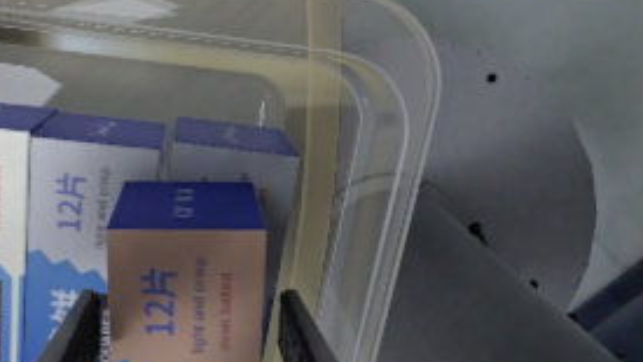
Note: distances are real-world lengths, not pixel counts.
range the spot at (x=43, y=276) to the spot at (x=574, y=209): 64.6 cm
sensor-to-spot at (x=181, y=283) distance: 17.3 cm
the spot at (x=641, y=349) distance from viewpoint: 114.5 cm
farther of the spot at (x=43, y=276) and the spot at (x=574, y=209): the spot at (x=574, y=209)
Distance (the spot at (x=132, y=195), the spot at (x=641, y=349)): 117.7 cm
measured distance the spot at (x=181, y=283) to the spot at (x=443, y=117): 50.2 cm
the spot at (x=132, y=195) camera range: 18.8 cm
